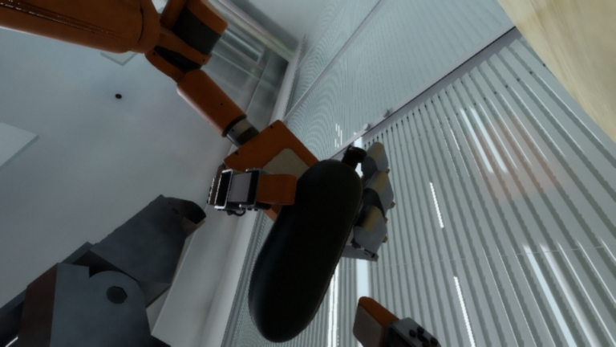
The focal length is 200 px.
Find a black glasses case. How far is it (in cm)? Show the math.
Location: (330, 200)
Edge pixels: (265, 338), (337, 159)
Apparent size = √((337 − 265)² + (338 − 159)²) = 193 px
Physical size ≈ 15.5 cm
Depth = focal length × physical size / apparent size = 200 × 15.5 / 193 = 16.1 cm
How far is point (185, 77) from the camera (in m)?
0.275
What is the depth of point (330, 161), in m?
0.193
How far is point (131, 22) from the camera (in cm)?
18.1
